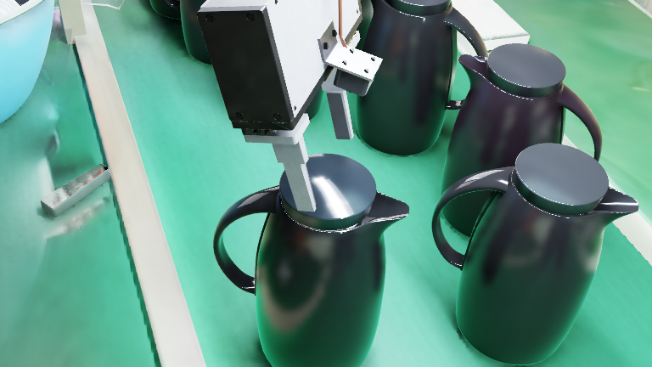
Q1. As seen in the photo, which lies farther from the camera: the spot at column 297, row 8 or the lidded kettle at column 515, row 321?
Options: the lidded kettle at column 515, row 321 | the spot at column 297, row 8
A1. the lidded kettle at column 515, row 321

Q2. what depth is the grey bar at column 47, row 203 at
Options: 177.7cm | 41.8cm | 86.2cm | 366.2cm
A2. 86.2cm

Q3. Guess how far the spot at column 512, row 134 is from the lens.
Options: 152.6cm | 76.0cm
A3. 76.0cm

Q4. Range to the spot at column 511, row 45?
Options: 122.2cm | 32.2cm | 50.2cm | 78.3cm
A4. 78.3cm

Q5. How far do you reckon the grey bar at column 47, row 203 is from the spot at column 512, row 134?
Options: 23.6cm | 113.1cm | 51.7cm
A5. 51.7cm

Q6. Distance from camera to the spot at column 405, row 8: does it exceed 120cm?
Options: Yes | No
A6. No

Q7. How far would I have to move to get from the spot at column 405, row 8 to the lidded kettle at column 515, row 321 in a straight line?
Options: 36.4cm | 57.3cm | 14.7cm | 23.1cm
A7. 36.4cm

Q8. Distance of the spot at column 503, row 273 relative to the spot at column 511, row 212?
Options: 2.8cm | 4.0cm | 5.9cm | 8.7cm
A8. 5.9cm

